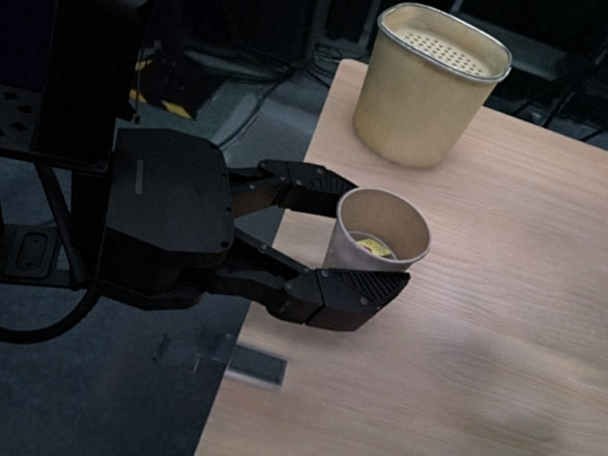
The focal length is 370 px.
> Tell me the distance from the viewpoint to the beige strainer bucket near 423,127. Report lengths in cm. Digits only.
39.1
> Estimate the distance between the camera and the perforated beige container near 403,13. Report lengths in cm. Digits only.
42.6
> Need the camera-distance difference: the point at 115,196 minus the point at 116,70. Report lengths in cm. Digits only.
3.8
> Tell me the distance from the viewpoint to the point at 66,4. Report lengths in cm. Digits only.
10.7
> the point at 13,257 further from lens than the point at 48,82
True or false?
True
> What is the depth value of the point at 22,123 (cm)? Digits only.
15.1
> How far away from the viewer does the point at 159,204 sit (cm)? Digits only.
16.9
